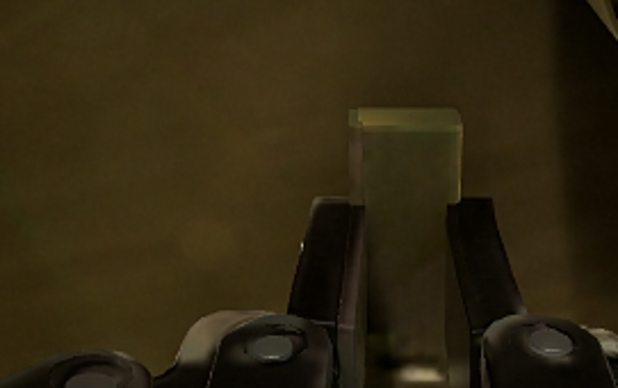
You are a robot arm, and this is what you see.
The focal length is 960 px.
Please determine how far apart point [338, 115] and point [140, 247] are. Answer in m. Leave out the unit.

0.044

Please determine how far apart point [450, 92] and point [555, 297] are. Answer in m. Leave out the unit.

0.043

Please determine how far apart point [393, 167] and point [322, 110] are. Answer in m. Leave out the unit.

0.033

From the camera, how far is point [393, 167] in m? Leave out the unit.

0.131

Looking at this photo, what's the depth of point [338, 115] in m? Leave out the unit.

0.162

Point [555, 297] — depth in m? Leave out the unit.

0.171

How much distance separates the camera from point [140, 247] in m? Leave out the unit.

0.176

